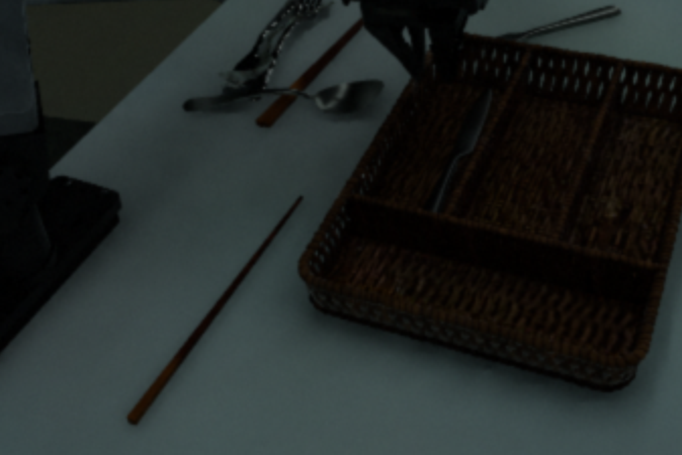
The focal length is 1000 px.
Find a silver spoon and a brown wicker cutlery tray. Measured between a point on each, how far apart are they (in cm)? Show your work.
Silver spoon: at (347, 94), depth ≈ 93.1 cm
Brown wicker cutlery tray: at (525, 223), depth ≈ 78.3 cm
Gap in the image plane ≈ 17.6 cm
Depth gap = 93.1 - 78.3 = 14.8 cm
Total distance = sqrt(gap in the image plane^2 + depth gap^2) = sqrt(17.6^2 + 14.8^2) = 23.0 cm
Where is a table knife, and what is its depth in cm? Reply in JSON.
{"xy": [462, 144], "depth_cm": 85.8}
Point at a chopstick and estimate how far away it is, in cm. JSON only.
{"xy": [136, 417], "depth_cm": 66.6}
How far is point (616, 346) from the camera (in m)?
0.683
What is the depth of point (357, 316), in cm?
71.9
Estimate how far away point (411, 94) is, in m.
0.879
